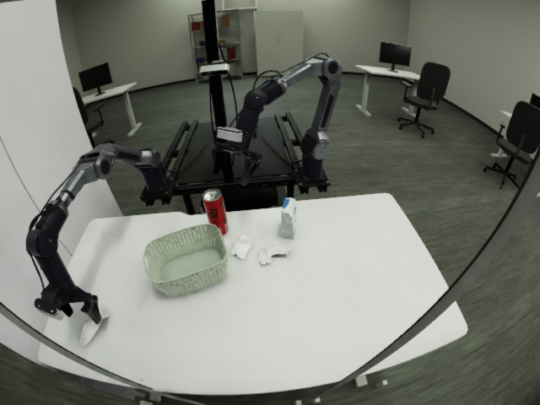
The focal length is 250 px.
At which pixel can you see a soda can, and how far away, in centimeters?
(218, 210), 67.0 centimeters

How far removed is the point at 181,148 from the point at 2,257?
0.96 meters

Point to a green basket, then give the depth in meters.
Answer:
[195, 272], 0.531 meters

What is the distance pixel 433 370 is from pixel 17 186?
1.92m

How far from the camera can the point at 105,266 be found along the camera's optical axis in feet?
2.12

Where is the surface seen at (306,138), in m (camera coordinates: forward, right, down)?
(0.839, 0.129, -0.224)

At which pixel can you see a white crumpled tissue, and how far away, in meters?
(88, 331), 0.457 meters

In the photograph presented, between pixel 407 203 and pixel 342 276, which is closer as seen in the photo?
pixel 342 276

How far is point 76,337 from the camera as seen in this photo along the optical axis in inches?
17.71

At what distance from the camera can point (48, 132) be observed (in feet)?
1.82

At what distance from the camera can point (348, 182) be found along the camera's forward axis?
2.19m

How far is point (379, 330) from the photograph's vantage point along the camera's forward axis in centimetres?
49.0

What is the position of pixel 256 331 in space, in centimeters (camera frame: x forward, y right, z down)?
(51.2, -3.2, 29.6)

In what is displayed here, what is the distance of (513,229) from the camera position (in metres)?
0.08

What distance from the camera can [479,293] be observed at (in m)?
1.20

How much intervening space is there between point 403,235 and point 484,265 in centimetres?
68.4

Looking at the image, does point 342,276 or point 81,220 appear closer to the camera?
point 342,276

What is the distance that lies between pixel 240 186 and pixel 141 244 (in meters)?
0.45

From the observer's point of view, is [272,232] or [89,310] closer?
[89,310]

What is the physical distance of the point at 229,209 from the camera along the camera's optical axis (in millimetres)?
1265
